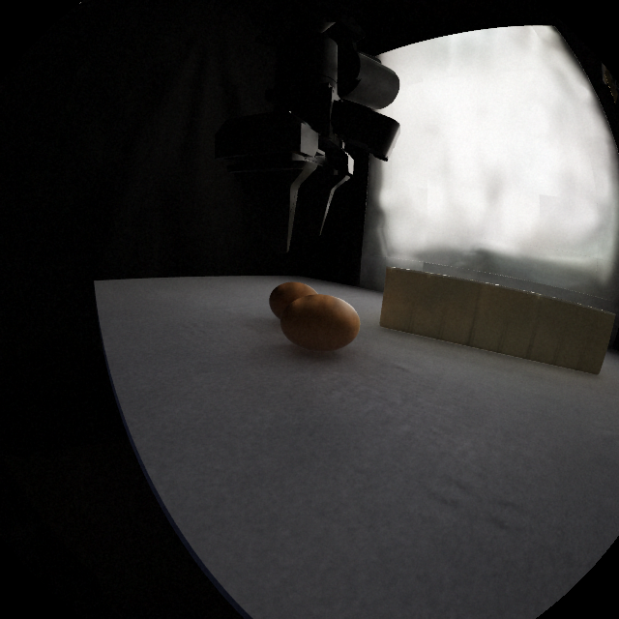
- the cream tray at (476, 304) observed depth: 232 millimeters
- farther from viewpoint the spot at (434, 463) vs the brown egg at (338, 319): the brown egg at (338, 319)
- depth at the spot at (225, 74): 785 millimeters
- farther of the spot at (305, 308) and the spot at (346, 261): the spot at (346, 261)
